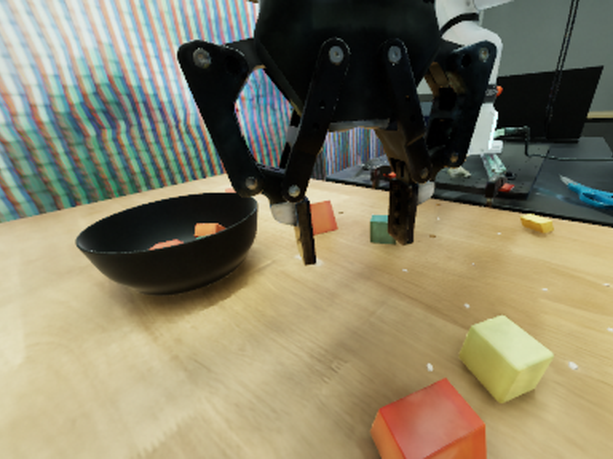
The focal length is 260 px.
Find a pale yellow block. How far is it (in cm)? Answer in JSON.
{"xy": [500, 346], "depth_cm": 15.2}
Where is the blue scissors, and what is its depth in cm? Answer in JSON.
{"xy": [602, 196], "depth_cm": 43.0}
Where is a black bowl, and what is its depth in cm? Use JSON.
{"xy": [123, 239], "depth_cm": 30.3}
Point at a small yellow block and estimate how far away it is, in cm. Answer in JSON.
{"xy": [548, 227], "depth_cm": 33.4}
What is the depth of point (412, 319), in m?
0.215
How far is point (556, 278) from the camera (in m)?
0.254
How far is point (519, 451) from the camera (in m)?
0.130
